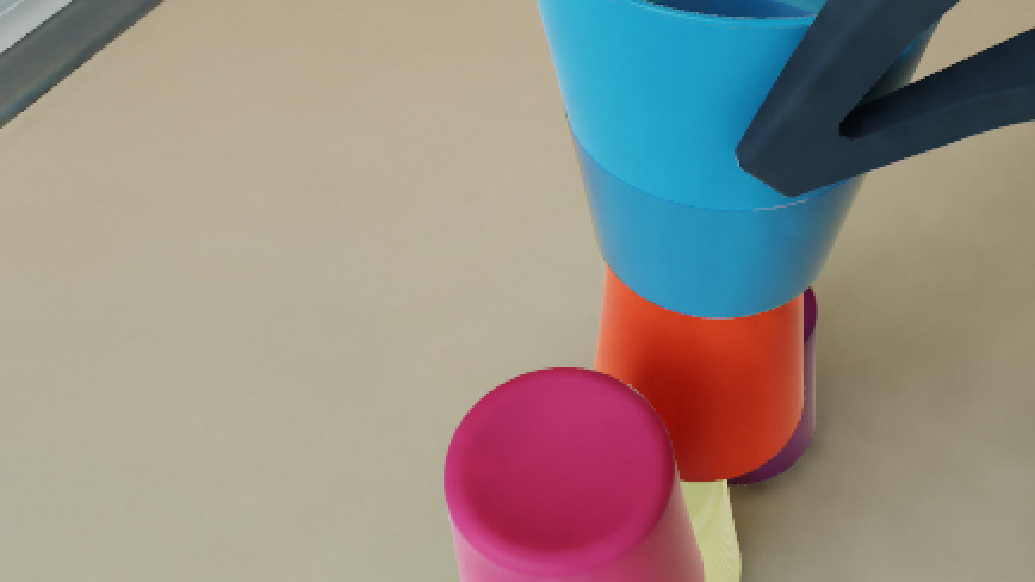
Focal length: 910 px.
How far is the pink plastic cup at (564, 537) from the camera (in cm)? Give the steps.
Actual span ~ 5.9 cm
Endpoints: (458, 559), (688, 513)
Span in pixels = sqrt((688 - 458)**2 + (559 - 513)**2) = 235 px
Distance from the camera = focal length * actual span / span in pixels = 910 * 5.9 / 235 = 22.8 cm
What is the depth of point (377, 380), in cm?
43.1
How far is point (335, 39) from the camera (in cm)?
56.5
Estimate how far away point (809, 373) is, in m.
0.363
